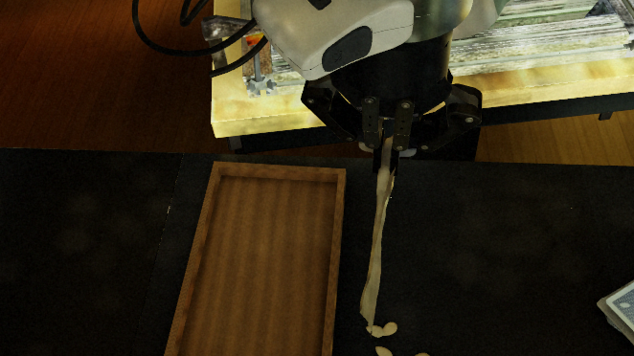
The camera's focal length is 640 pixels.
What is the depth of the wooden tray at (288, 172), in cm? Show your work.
Physical size ≈ 14.3 cm
Endpoints: (219, 168), (337, 175)
Apparent size = √((337 − 219)² + (175 − 168)²) = 118 px
Distance from the camera = focal length × physical size / apparent size = 640 × 14.3 / 118 = 77.6 cm
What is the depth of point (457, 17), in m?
0.363
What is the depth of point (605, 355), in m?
0.597
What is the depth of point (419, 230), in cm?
71.0
